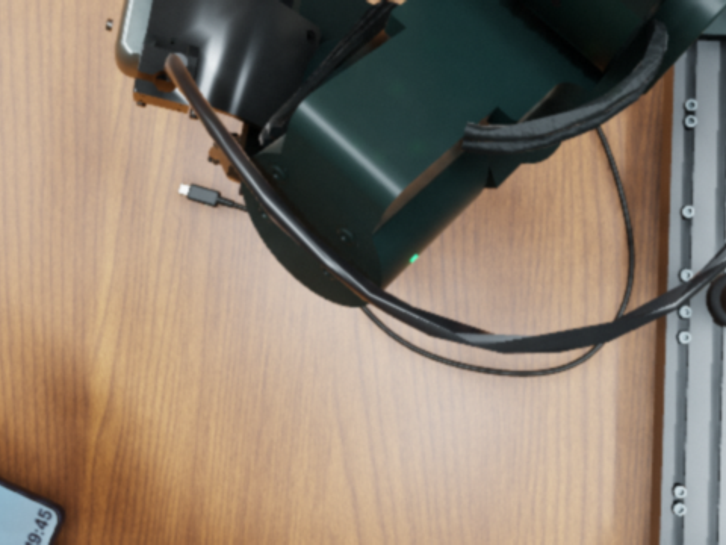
Q: What's the distance from my viewpoint to the black charging cable plug at [191, 191]?
A: I'd say 477 millimetres.
Q: Checking: how far is the spot at [598, 202] from my camera right now?
A: Estimated at 454 millimetres.
Q: How much distance separates the camera from the spot at [714, 403]?
A: Around 411 millimetres.
Q: Give the depth of the spot at [12, 230] relative to the camera.
A: The depth is 495 millimetres.
